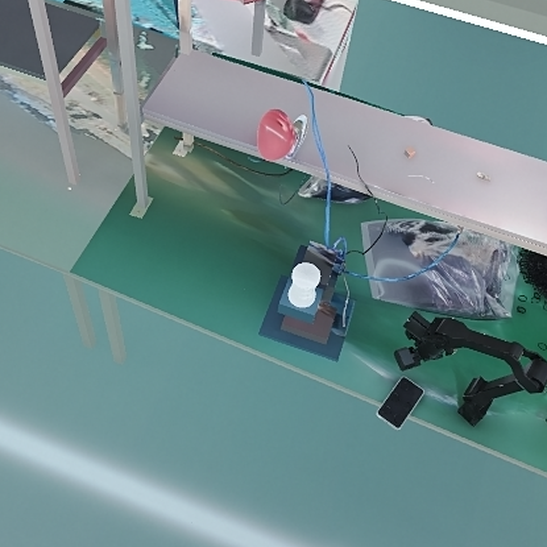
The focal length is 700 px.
* **the blue machine near (291, 306) depth estimate:** 206 cm
* **the blue machine near (291, 306) ↔ the surface at (207, 75) distance:** 78 cm
* **the surface at (207, 75) depth (from camera):** 219 cm
* **camera range to the surface at (543, 216):** 201 cm
